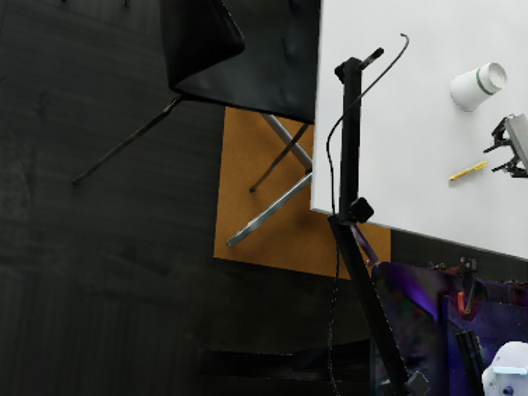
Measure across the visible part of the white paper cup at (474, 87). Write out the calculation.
Real size ~ 13.1 cm
Edge pixels: (452, 99), (506, 72)
Size in the image = sqrt((506 - 452)**2 + (99 - 72)**2) = 60 px
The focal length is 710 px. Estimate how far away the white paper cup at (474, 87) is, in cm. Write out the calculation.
Depth = focal length * real size / size in the image = 710 * 13.1 / 60 = 155.0 cm
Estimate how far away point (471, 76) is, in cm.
156.4
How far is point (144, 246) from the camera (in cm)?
185.8
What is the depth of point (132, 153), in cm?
190.1
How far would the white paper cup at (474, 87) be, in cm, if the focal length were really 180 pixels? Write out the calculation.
Depth = focal length * real size / size in the image = 180 * 13.1 / 60 = 39.3 cm
